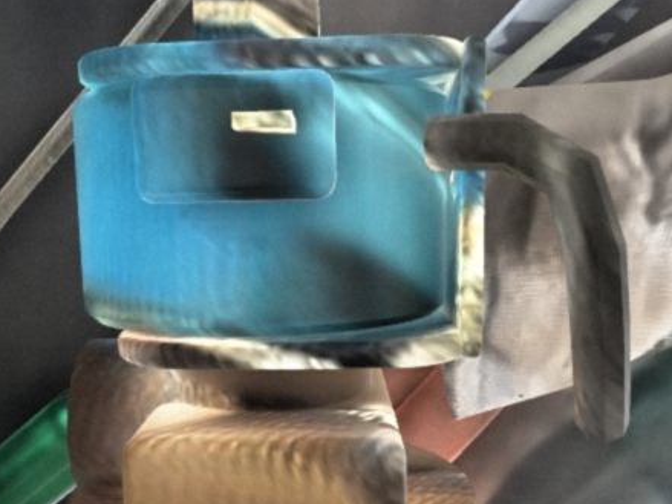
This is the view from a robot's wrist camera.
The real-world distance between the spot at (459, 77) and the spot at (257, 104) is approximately 0.9 in.
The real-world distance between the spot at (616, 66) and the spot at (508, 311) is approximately 2.1 in.
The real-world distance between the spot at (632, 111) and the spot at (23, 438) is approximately 6.1 in.
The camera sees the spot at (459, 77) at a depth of 2.9 in.
